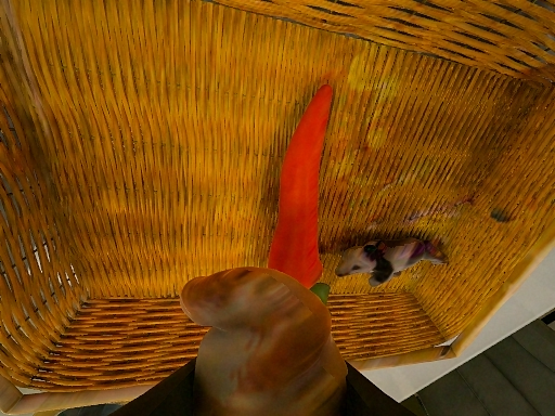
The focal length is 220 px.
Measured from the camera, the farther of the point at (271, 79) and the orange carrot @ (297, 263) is the orange carrot @ (297, 263).
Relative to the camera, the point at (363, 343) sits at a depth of 22 cm.
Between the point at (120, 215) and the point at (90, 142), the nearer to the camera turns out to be the point at (90, 142).
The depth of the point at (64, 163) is 15 cm.
